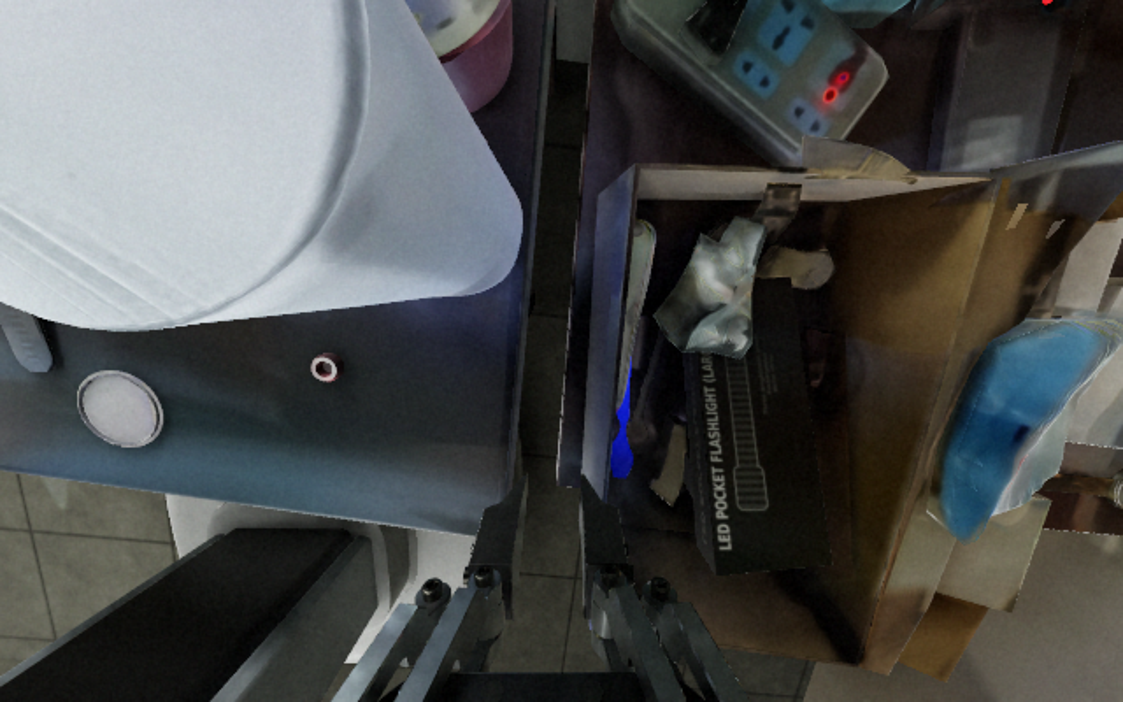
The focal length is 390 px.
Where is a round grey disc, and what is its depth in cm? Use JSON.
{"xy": [121, 406], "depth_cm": 21.1}
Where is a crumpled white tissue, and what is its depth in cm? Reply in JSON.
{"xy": [725, 311], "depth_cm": 28.1}
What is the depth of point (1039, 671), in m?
0.58
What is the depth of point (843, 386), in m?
0.31
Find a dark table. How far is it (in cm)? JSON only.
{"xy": [630, 100], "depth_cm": 30.5}
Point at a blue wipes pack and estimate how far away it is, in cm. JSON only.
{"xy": [1008, 379], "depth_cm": 23.0}
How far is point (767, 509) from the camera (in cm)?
25.8
